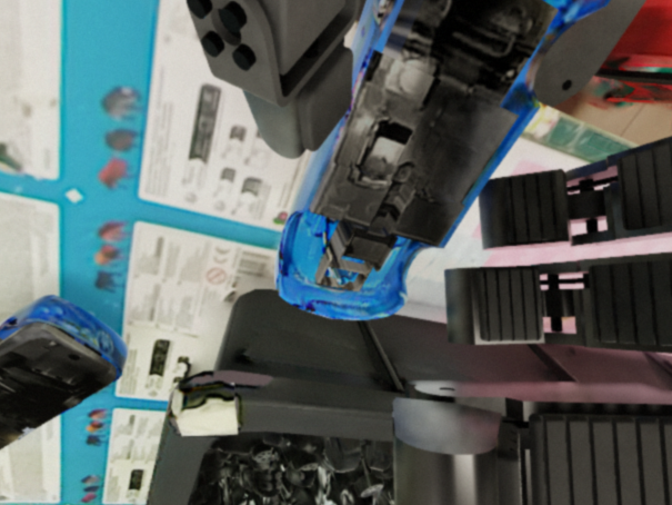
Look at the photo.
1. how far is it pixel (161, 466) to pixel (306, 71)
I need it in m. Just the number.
0.142
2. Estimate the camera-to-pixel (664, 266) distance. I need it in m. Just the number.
0.098
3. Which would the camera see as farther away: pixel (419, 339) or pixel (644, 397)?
pixel (419, 339)
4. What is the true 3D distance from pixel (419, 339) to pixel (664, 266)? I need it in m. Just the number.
0.138
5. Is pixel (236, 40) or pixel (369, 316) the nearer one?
pixel (236, 40)
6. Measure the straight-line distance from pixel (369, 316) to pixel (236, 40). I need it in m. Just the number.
0.110
